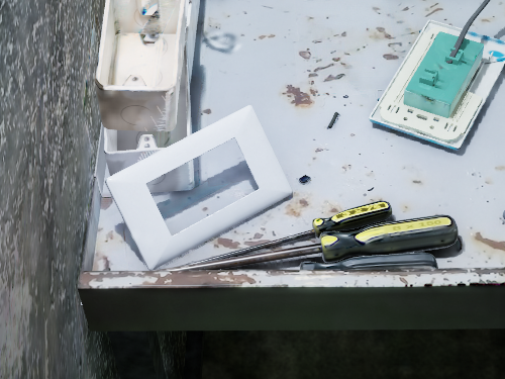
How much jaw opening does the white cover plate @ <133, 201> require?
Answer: Roughly 2.8 inches.
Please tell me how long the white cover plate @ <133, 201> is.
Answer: Roughly 4.7 inches.
